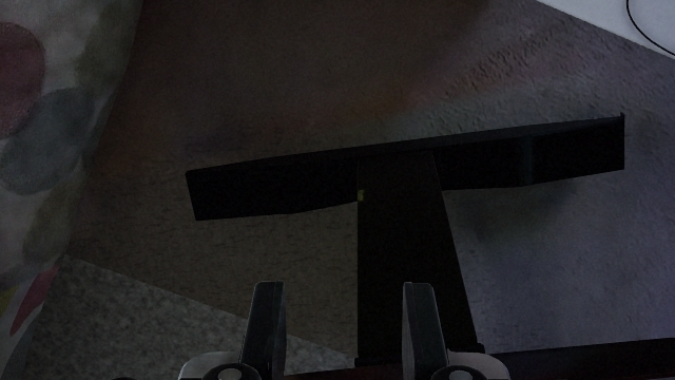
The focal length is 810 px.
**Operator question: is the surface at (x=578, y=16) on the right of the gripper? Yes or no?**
yes

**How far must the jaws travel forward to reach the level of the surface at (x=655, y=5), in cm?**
30.5 cm

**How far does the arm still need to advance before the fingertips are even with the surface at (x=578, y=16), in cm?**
30.6 cm

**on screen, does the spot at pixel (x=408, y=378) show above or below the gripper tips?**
below

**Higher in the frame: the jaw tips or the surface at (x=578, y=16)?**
the surface at (x=578, y=16)

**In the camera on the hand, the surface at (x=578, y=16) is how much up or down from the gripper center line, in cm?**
up by 1.8 cm

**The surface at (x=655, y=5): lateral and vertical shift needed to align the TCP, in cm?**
right by 18.5 cm; up by 2.5 cm

